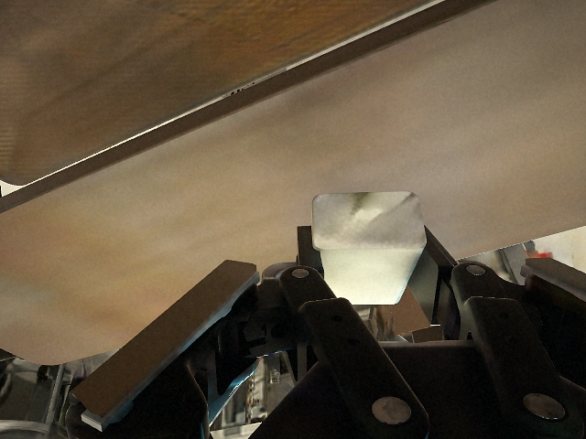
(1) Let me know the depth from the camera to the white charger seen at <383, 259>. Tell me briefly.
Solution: Looks like 15.0 cm.
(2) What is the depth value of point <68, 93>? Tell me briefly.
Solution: 31.9 cm from the camera.
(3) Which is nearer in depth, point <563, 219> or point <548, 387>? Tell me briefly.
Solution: Point <548, 387> is closer to the camera.
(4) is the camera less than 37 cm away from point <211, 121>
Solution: Yes.
